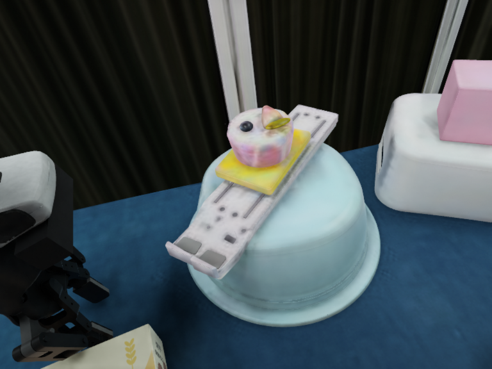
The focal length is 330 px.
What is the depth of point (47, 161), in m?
0.253
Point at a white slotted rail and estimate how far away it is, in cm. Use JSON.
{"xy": [245, 214], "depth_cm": 31.9}
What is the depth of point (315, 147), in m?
0.386
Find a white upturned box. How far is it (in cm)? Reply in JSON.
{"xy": [421, 166], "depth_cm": 38.9}
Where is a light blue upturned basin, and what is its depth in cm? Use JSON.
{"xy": [327, 229], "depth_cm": 31.8}
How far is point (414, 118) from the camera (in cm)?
43.4
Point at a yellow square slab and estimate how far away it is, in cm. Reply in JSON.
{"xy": [254, 177], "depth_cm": 33.7}
